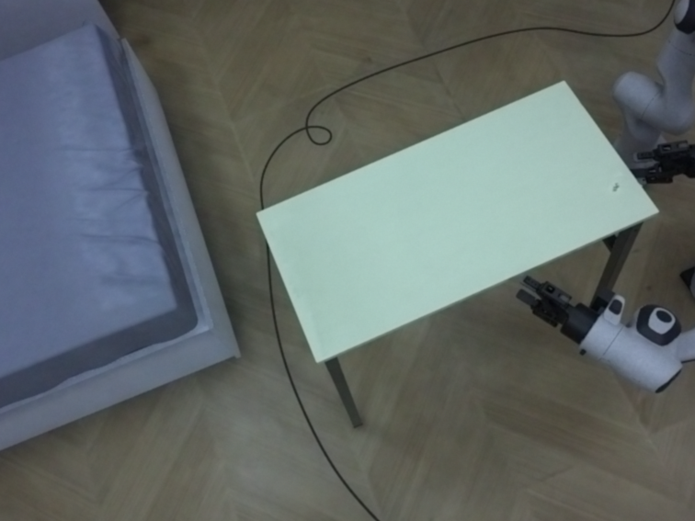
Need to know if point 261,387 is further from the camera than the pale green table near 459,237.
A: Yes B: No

A

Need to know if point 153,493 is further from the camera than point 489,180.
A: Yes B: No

A

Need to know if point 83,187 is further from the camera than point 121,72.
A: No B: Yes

A

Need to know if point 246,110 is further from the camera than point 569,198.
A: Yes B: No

A

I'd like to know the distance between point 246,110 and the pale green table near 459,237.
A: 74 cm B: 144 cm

B

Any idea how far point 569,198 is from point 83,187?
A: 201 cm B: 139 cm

B

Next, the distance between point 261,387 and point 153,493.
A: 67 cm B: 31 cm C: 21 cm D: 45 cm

D

